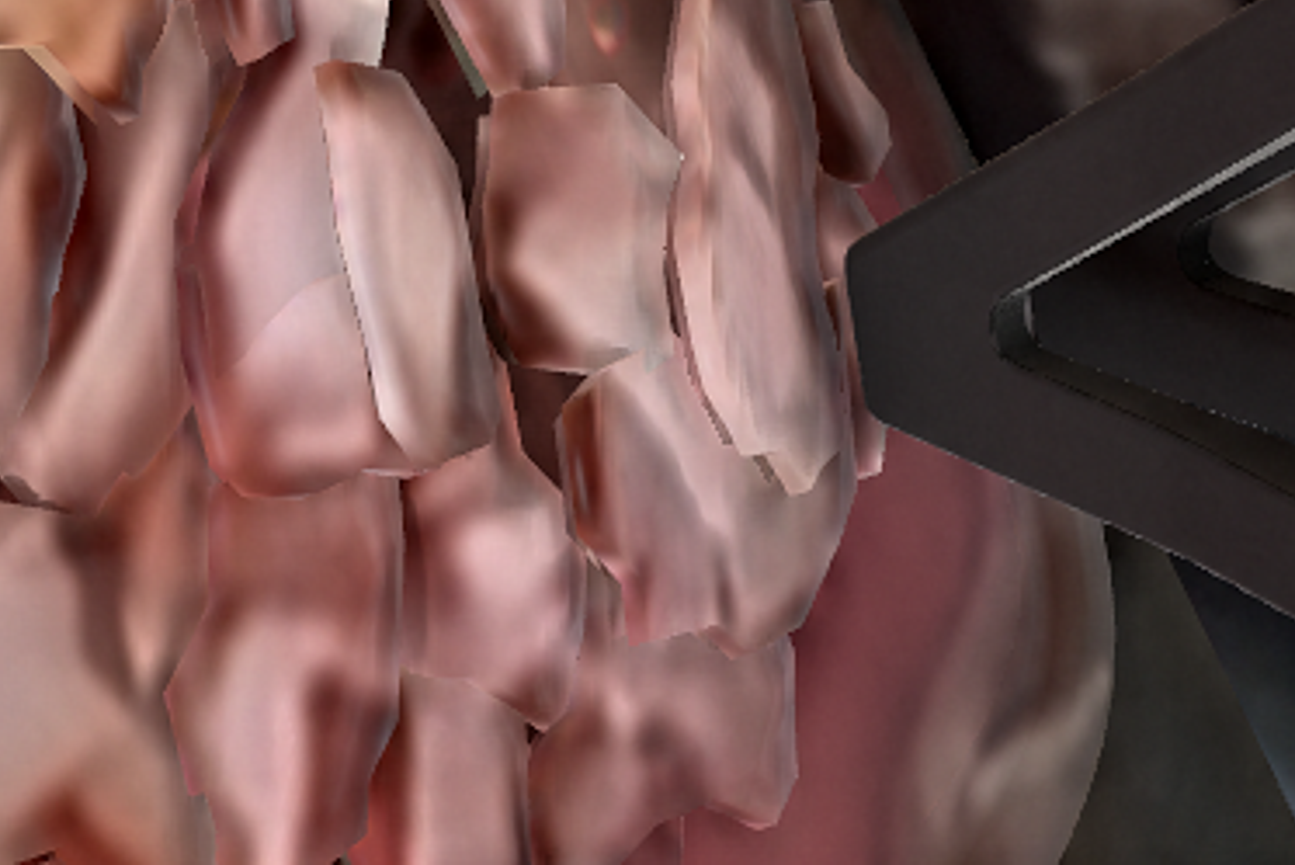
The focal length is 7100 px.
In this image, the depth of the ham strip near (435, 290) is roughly 53cm.
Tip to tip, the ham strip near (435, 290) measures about 3cm.
